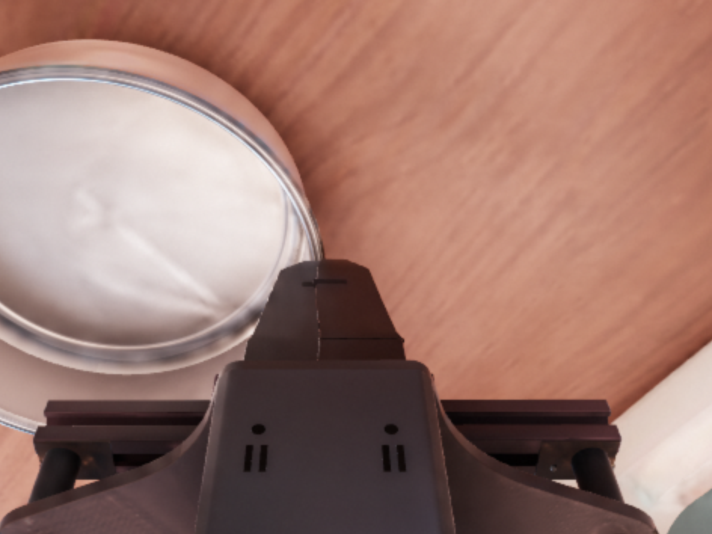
(1) Tell me which of the spot at pixel <68, 160> and the spot at pixel <593, 415> is more distant from the lens. Answer in a sentence.
Solution: The spot at pixel <68, 160> is deeper.
(2) Tell me which of the spot at pixel <325, 487> and the spot at pixel <314, 33> is more distant from the lens. Answer in a sentence.
Solution: The spot at pixel <314, 33> is deeper.
(3) Tell me which of the spot at pixel <447, 311> and the spot at pixel <26, 151> is more distant from the lens. Answer in a sentence.
Solution: The spot at pixel <447, 311> is deeper.
(4) The spot at pixel <26, 151> is how far from the spot at pixel <314, 33>? Answer in a sentence.
Solution: I get 7.1 centimetres.
(5) Estimate how far from the lens the spot at pixel <625, 374> is. Tell me briefly.
Solution: About 22.7 centimetres from the camera.
(6) What distance is there between the spot at pixel <625, 374> and the spot at pixel <68, 160>? Answer in a sentence.
Solution: I'd say 15.1 centimetres.
(7) How long would a straight line from the spot at pixel <593, 415> to the spot at pixel <325, 487> be? Tell me briefly.
Solution: Straight line: 7.1 centimetres.
